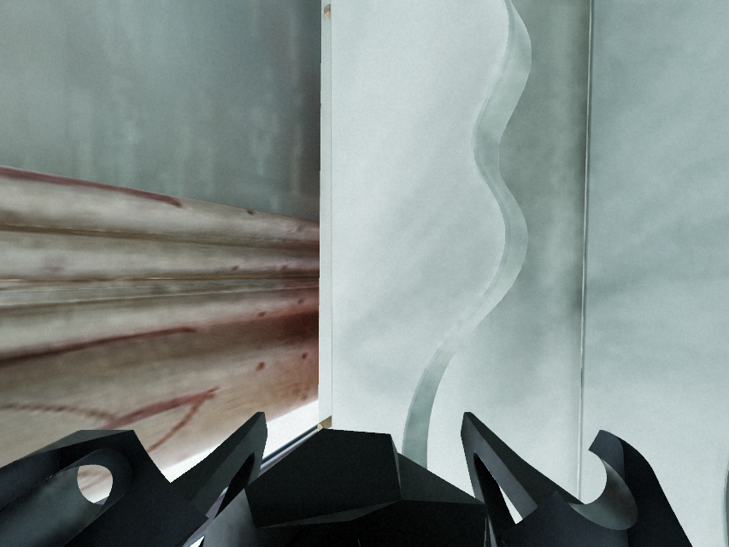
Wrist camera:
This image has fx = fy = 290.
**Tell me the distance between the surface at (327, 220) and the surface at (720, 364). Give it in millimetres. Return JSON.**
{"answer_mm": 228}

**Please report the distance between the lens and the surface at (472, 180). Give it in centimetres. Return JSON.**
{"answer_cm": 9}

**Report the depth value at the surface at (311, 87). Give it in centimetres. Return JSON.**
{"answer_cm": 68}

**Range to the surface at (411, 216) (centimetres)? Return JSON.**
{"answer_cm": 10}

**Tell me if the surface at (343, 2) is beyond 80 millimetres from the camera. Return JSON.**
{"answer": true}

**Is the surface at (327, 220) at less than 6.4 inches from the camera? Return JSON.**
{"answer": false}

